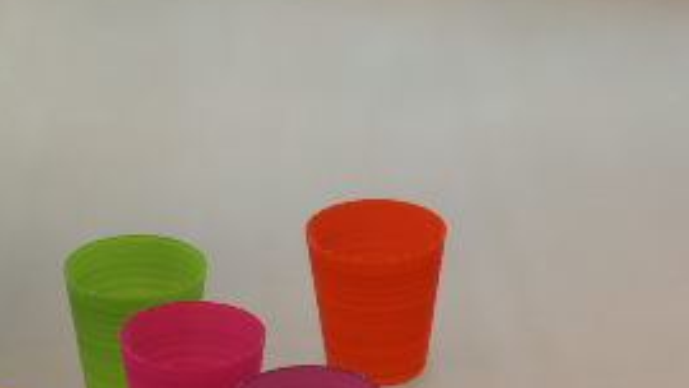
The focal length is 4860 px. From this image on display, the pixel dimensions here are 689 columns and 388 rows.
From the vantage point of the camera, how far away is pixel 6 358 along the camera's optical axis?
8.666ft

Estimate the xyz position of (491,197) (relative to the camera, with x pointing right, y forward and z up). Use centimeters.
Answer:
(8.5, 281.9, -0.2)

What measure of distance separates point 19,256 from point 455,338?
0.27 metres

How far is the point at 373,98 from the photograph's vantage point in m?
2.94

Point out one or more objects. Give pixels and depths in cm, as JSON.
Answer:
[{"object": "red-orange plastic cup", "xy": [355, 248], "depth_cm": 263.5}]

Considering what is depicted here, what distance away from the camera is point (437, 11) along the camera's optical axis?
3.06 metres

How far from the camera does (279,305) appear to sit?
269.7 cm

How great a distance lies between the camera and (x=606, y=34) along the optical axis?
3028 millimetres

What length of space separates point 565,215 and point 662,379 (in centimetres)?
20.6

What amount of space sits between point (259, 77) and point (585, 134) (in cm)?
21.3

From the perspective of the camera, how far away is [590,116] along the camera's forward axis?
9.578 feet

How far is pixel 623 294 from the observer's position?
270.6 cm

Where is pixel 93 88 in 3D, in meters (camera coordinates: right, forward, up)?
(-0.153, 2.961, 0.065)

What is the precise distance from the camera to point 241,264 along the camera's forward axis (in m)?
2.74

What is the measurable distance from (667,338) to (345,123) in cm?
33.1
